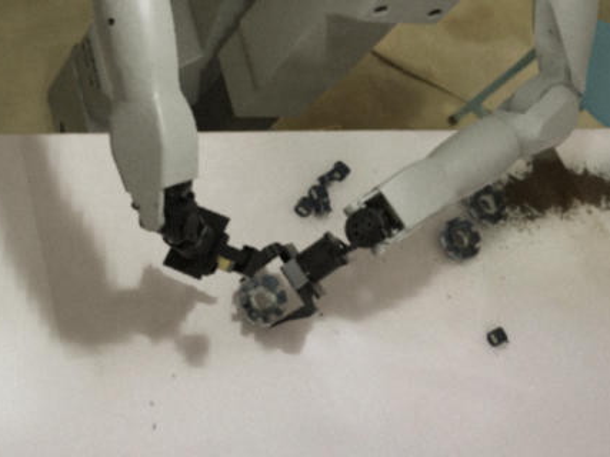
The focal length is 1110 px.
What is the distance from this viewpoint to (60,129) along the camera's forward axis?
2659 millimetres

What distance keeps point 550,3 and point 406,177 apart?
0.42 m

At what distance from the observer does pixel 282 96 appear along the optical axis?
2253mm

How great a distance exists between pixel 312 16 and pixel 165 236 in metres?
0.68

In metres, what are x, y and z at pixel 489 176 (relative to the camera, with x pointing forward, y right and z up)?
(1.852, 0.308, 0.087)

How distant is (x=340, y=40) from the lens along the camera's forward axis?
209.2cm

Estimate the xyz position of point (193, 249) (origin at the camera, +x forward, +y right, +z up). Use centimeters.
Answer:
(158.5, -16.0, -3.0)

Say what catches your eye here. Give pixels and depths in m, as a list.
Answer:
- dark grey ring (272, 283): 1.823 m

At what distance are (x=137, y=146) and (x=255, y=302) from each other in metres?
0.43

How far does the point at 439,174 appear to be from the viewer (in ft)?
5.91

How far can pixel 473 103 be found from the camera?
3.36 metres

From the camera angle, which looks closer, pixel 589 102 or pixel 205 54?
pixel 205 54

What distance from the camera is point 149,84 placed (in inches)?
57.28

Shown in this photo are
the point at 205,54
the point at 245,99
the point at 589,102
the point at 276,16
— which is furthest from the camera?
the point at 589,102

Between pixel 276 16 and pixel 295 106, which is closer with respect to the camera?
pixel 276 16

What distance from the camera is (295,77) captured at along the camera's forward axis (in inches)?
86.15

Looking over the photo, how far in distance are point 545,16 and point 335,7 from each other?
36.7 centimetres

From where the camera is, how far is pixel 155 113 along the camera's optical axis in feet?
4.76
